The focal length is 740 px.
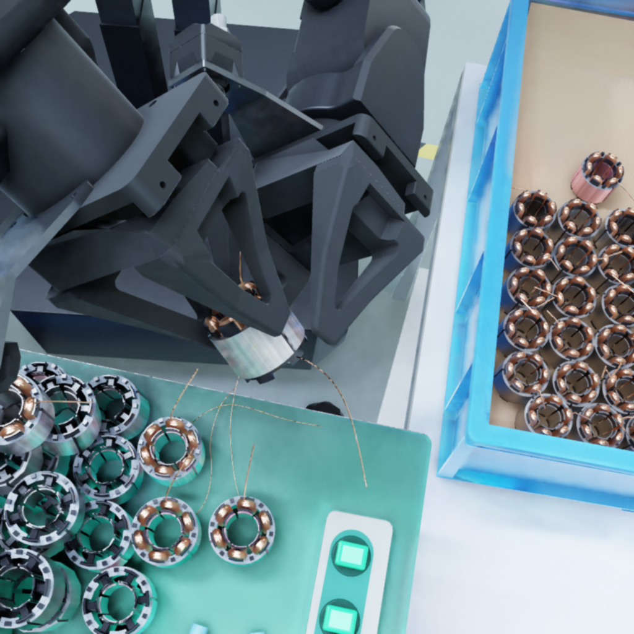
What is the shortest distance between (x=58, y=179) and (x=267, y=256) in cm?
9.2

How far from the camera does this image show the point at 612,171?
2.135 feet

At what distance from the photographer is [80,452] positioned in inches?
16.51

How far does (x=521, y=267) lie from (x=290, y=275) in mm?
270

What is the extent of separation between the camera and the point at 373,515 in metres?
0.451

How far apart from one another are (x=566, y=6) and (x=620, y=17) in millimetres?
54

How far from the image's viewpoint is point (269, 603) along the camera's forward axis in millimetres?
429

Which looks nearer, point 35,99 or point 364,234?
point 35,99

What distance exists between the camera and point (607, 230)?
0.628 metres

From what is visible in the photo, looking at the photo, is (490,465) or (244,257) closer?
(244,257)

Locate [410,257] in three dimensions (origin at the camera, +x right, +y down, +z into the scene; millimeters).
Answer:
(46, -29, 362)

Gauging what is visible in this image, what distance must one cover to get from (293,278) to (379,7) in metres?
0.161

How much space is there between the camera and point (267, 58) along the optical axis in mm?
1367

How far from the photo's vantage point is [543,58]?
72.6 cm

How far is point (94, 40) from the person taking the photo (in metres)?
1.355

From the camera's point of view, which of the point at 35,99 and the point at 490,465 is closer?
the point at 35,99

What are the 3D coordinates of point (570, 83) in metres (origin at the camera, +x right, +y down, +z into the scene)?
(0.247, -0.227, 0.718)
